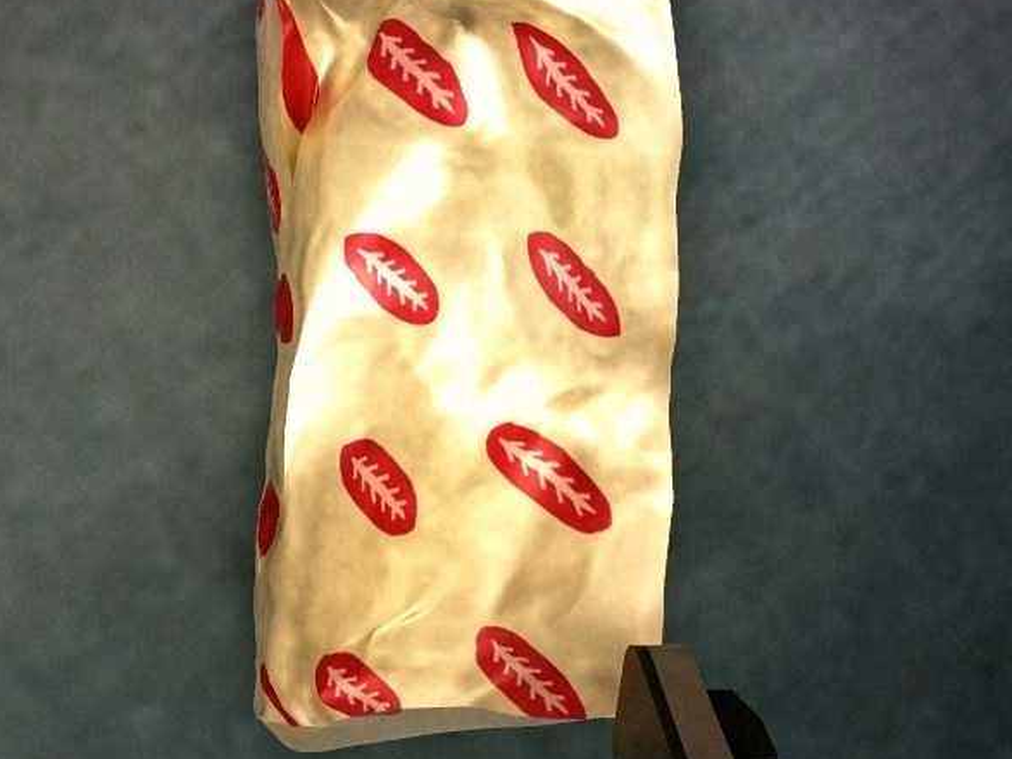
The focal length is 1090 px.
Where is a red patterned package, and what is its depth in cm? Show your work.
Position in the image: (450, 221)
Edge pixels: (277, 351), (672, 352)
Size in pixels = √((672 − 277)² + (352 − 351)²) = 395 px
Physical size ≈ 6.7 cm
Depth = focal length × physical size ÷ size in pixels = 1090 × 6.7 ÷ 395 = 18.5 cm
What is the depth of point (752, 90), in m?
0.222
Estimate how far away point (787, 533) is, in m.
0.222
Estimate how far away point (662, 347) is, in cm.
18.4
